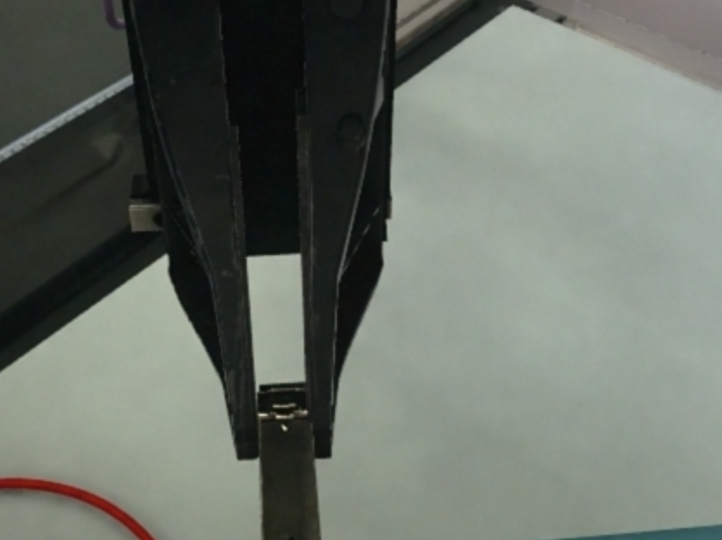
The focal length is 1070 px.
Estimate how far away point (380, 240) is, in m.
0.324
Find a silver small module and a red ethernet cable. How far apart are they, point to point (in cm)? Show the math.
Silver small module: at (289, 482), depth ≈ 24.9 cm
Red ethernet cable: at (78, 496), depth ≈ 56.7 cm
Gap across the image ≈ 15.4 cm
Depth gap = 56.7 − 24.9 = 31.8 cm
Total distance = √(gap across the image² + depth gap²) = √(15.4² + 31.8²) = 35.3 cm
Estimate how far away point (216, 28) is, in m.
0.264
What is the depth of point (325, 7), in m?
0.264
